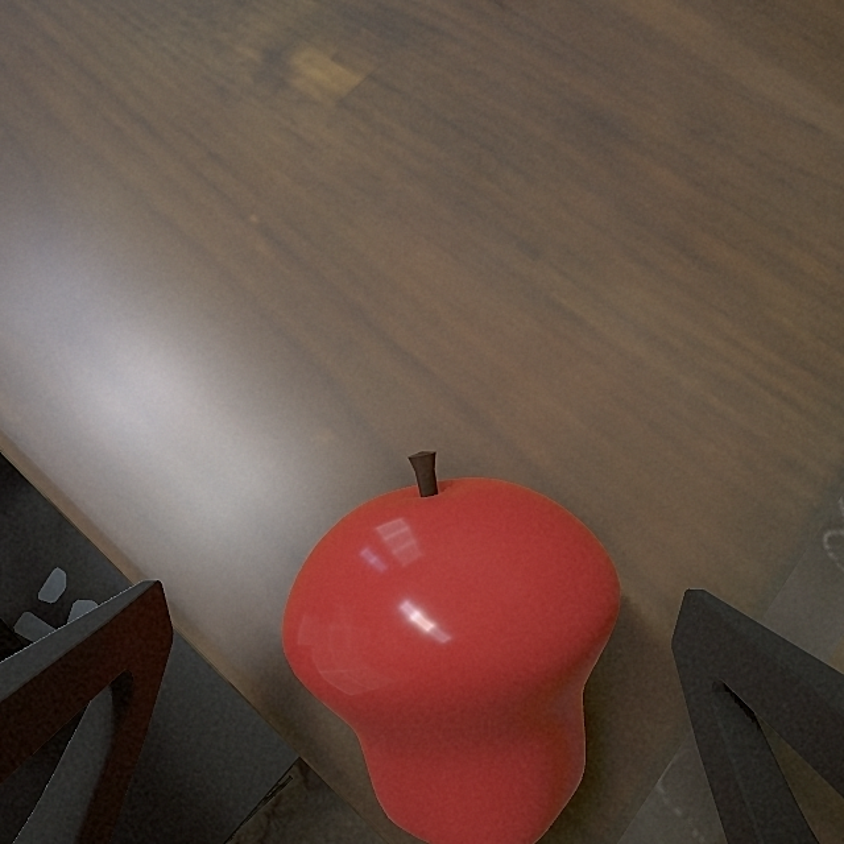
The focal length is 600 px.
How far from the tips of my gripper is point column 60, row 271? (Unit: mm) Digits only. 132
How far does the hand need to go straight ahead to be even with point column 474, row 90? (Unit: mm) Digits only. 123
How far does the arm still need to advance before the fingertips are even with point column 77, row 135? (Unit: mm) Digits only. 110
How far across, left or right, is point column 77, row 135 from the jaws? (Unit: mm) left 100
Is the tool tip left of point column 474, row 90? yep
Would you say the end effector should go up or down, in its camera view, to point directly at point column 77, row 135? up
